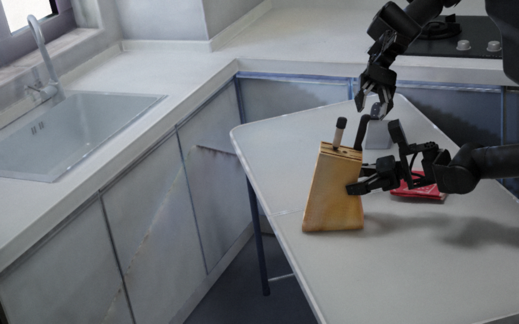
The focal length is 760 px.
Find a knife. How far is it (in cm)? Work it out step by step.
Location: (337, 143)
Edge pixels: (334, 150), (343, 116)
Apparent size = sqrt((343 - 334)^2 + (150 - 116)^2) = 35 px
Actual size ≈ 8.9 cm
Depth = focal length * actual size / apparent size = 760 * 8.9 / 35 = 193.3 cm
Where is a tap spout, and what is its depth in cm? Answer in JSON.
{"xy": [53, 75], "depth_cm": 261.8}
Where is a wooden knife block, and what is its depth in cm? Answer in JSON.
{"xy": [331, 199], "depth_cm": 187.4}
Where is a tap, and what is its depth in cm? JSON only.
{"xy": [60, 95], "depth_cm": 264.8}
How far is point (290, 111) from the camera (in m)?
2.839
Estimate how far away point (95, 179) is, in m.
2.126
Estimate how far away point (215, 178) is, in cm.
280.6
